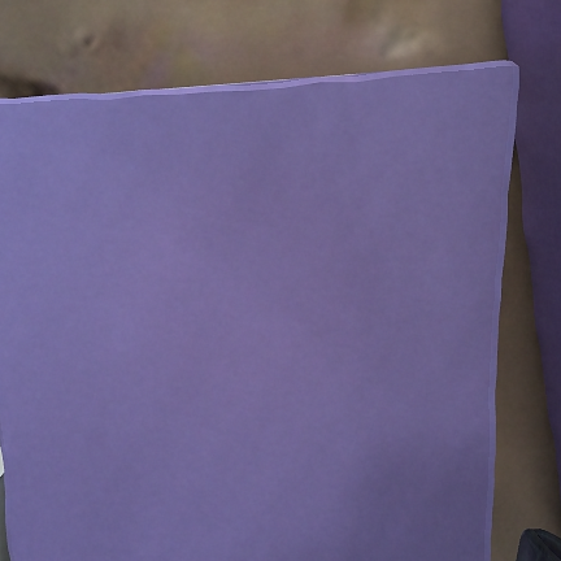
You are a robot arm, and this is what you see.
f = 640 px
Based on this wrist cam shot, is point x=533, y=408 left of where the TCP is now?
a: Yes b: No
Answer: b
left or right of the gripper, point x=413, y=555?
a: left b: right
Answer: b
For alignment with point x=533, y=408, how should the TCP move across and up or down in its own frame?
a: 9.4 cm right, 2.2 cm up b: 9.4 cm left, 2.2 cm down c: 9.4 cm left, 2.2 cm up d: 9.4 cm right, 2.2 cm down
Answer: d
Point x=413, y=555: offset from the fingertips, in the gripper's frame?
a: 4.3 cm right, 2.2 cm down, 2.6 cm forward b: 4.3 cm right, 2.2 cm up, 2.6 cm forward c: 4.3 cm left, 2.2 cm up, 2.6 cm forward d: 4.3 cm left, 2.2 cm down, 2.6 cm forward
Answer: a
